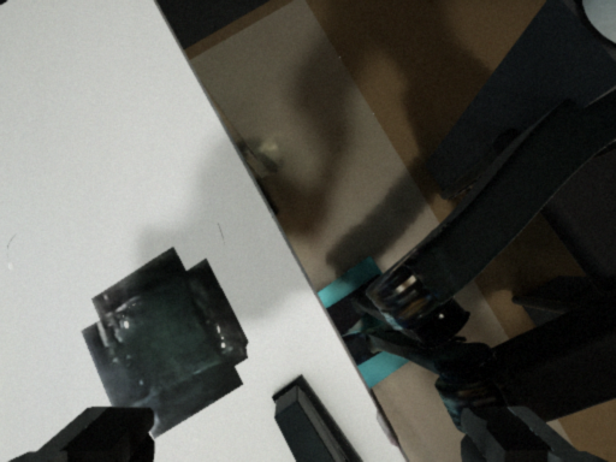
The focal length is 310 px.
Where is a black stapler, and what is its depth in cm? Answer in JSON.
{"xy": [291, 414], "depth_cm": 24.8}
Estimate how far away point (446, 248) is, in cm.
46.6
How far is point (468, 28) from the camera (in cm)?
107.8
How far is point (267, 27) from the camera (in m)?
1.171
